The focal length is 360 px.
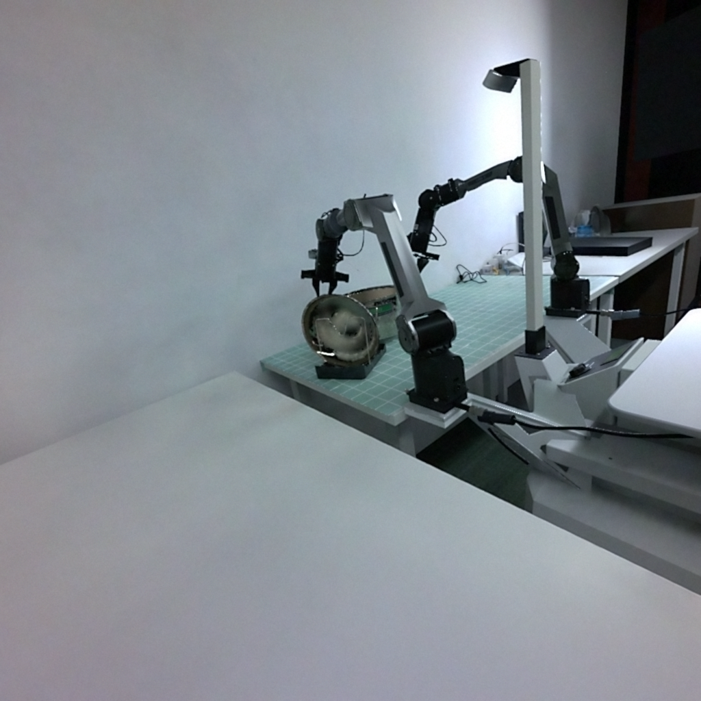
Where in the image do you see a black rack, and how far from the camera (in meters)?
(325, 373), 0.925 meters

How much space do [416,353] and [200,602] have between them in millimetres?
476

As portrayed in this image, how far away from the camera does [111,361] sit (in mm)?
929

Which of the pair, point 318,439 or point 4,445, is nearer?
point 318,439

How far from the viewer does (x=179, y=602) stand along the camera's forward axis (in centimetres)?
41.6

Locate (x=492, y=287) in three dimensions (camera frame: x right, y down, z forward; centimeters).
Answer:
(60.6, -26.7, 154.1)

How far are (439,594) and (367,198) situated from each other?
0.664 meters

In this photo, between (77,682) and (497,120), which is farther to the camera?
(497,120)

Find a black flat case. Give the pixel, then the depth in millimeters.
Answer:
(610,248), 1709 millimeters

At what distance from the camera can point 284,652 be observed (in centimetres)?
34.8

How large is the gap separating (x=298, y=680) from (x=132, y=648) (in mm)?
188

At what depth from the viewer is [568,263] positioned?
0.963 metres

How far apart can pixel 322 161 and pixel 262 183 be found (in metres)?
0.238

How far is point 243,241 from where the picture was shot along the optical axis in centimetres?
108.5

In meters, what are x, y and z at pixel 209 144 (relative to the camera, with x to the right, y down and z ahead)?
(-0.384, -0.563, 0.985)

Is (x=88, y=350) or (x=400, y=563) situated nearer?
(x=400, y=563)

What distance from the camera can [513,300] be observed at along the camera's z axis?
1306 mm

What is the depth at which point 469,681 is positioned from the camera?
302mm

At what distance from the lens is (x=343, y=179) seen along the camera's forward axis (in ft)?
4.148
